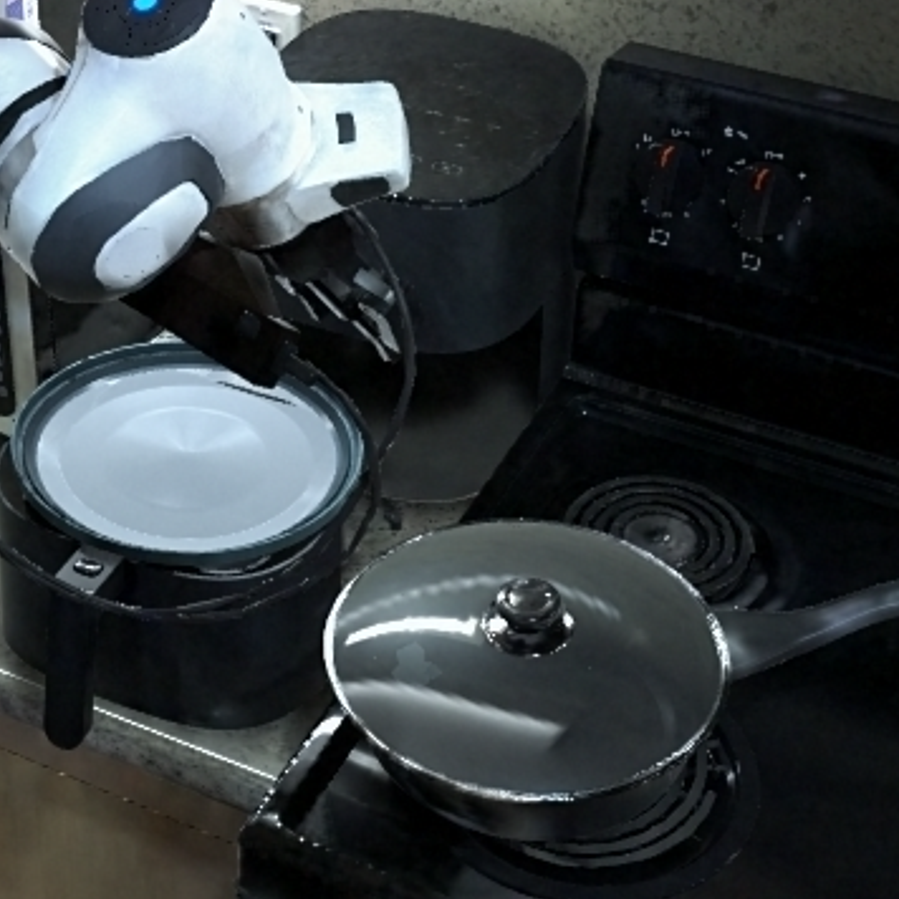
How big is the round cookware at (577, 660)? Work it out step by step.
True size ≈ 26.4 cm
Opposite edges: (326, 660), (729, 660)
Apparent size = 729 - 326 = 403 px
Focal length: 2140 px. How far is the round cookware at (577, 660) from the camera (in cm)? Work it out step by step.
Depth = focal length * true size / apparent size = 2140 * 26.4 / 403 = 140.2 cm
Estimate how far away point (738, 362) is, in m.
1.690
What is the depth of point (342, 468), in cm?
156.9
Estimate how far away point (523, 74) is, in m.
1.697
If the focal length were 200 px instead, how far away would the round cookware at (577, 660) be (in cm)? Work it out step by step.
Depth = focal length * true size / apparent size = 200 * 26.4 / 403 = 13.1 cm
